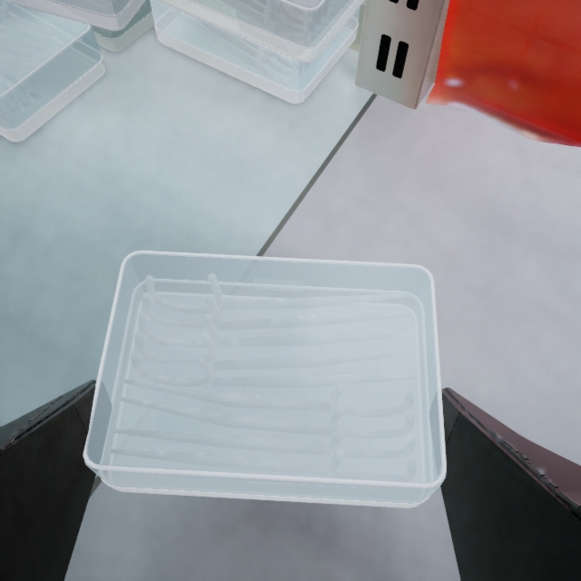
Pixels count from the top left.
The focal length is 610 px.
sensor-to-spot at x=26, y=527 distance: 0.11 m
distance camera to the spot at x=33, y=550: 0.11 m
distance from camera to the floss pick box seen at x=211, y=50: 0.27 m
